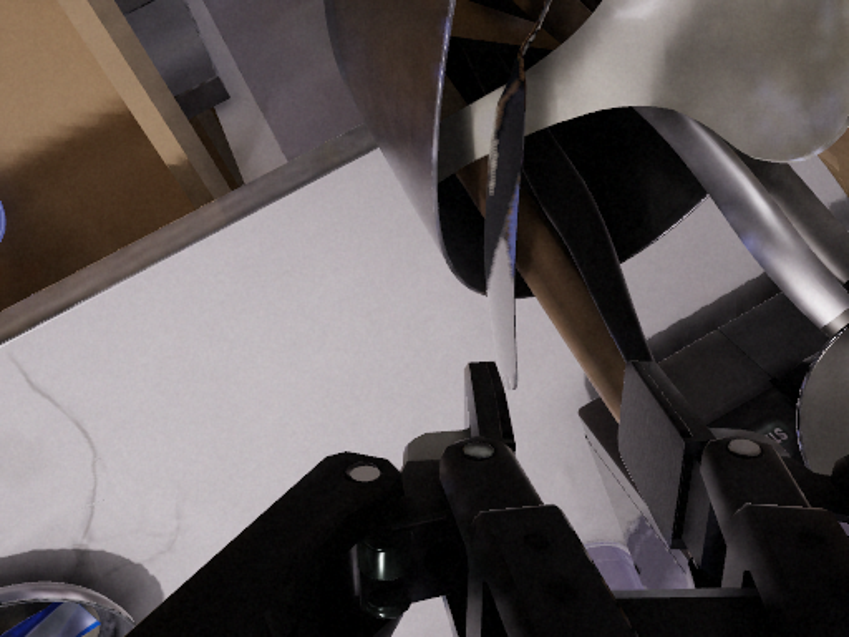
The along-axis distance from the fingertips to the point at (126,113) works out to 38.6 cm.
Relative to my fingers, the point at (126,113) is on my left.
From the fingertips, the distance to the black kitchen utensil at (592,246) comes to 9.9 cm.
Lining up the fingers on the spatula at (509,193) means moving them 0.5 cm left and 3.6 cm up.
In this image, the point at (378,400) sits on the gripper's left.
Projected onto the approach axis, the distance from the fingertips to the spatula at (509,193) comes to 5.0 cm.
